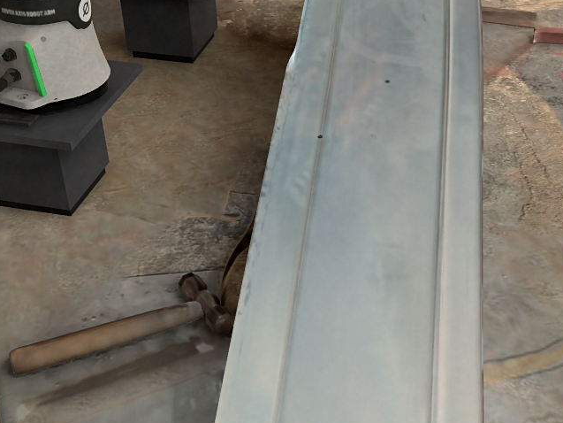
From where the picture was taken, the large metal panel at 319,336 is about ninety-seven centimetres away.
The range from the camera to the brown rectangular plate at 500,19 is one hundred ninety centimetres.
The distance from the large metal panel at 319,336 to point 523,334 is thirty-three centimetres.
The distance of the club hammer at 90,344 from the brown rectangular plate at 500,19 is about one hundred fourteen centimetres.
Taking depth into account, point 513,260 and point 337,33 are thirty-nine centimetres apart.
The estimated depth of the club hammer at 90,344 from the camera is one hundred sixteen centimetres.
